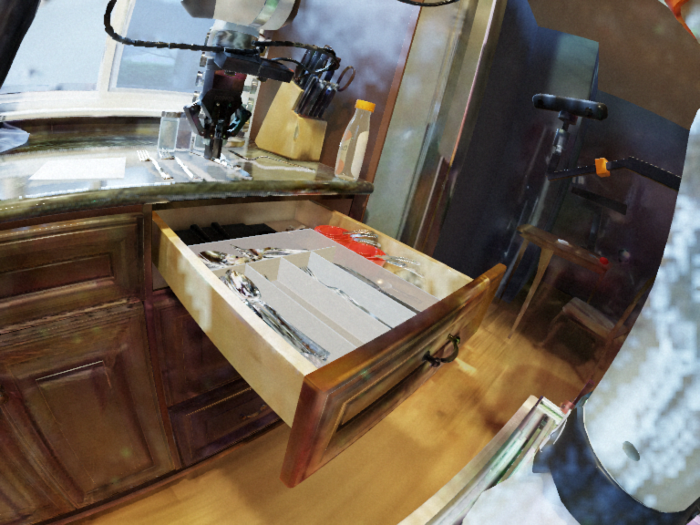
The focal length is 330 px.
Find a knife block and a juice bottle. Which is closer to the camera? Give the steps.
Knife block: at (287, 126), depth: about 79.7 cm
Juice bottle: at (355, 147), depth: about 70.4 cm
Comparison: 70.4 < 79.7
Answer: juice bottle
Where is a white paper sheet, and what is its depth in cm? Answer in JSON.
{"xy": [94, 169], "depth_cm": 40.6}
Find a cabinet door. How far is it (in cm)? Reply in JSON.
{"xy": [110, 435], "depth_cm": 51.7}
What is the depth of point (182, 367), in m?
0.613
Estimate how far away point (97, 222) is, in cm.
37.3
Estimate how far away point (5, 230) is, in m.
0.270
